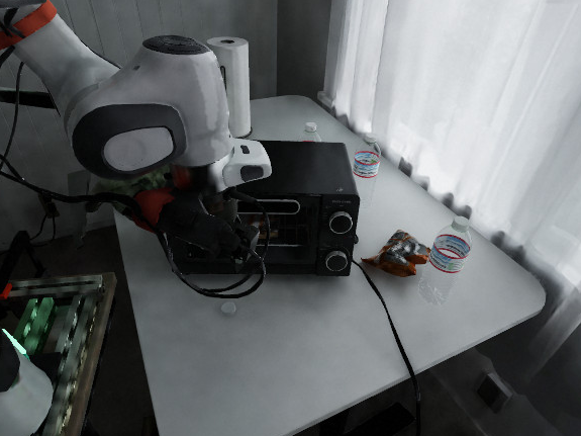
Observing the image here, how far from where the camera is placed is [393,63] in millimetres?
1102

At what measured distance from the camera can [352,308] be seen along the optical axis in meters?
0.76

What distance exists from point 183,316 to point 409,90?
0.84m

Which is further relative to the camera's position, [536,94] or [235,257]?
[536,94]

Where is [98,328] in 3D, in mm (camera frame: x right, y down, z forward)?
(-344, 198, 701)

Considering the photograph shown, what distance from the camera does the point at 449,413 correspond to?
1.34 metres

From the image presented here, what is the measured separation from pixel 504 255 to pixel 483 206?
0.12 metres

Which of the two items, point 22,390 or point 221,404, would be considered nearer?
point 22,390

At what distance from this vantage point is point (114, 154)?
39.6cm

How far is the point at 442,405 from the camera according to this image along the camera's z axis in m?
1.36

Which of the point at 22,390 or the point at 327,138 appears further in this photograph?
the point at 327,138

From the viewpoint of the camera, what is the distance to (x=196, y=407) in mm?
596

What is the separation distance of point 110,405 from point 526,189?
141.4 cm

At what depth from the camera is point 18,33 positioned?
0.38m

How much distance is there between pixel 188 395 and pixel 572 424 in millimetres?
862

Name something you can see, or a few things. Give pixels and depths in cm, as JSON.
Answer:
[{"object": "water bottle", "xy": [437, 290], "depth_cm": 73.6}, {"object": "orange snack bag", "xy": [395, 260], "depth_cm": 79.0}]

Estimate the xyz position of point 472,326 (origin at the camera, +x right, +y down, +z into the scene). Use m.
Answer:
(0.344, 0.205, 0.731)

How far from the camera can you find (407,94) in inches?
43.34
